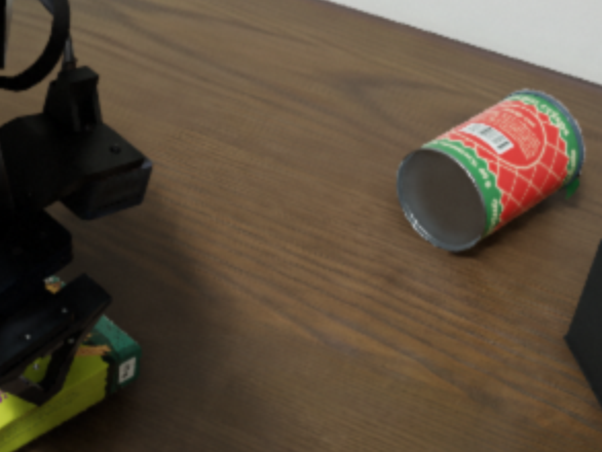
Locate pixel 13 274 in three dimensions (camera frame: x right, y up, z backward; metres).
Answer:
(-0.127, -0.022, -0.625)

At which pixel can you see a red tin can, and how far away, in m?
(490, 165), 0.855 m

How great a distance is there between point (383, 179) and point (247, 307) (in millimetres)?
157

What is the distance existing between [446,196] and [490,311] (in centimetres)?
7.3

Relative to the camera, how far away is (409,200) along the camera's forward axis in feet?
2.924

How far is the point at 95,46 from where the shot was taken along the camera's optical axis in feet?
3.289

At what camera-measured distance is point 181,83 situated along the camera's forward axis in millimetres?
983

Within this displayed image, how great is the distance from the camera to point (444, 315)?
0.844m

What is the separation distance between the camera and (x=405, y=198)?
89.4 cm

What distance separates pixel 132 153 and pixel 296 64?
0.358 metres

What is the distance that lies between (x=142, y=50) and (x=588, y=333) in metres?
0.381

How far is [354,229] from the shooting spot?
0.891 metres

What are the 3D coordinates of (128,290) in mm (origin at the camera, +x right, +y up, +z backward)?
(-99, -37, -820)

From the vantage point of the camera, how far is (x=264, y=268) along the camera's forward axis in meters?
0.852

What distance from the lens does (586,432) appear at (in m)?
0.791
